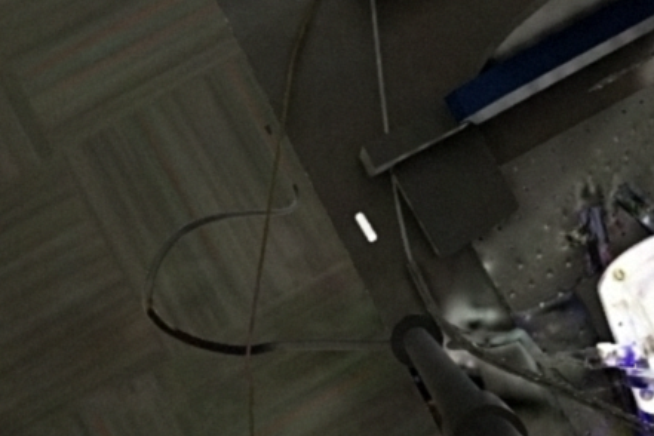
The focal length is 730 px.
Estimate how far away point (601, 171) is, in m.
0.878
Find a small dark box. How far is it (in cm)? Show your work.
Pixel: (464, 203)
Endpoints: (413, 213), (499, 167)
Size in pixels = √((499 - 413)² + (213 - 167)²) = 98 px
Actual size ≈ 11.1 cm
Distance = focal length · actual size / size in pixels = 730 · 11.1 / 98 = 82.7 cm
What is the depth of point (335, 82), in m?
0.885
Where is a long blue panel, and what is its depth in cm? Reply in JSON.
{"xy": [549, 45], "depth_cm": 71.5}
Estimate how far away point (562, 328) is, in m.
0.856
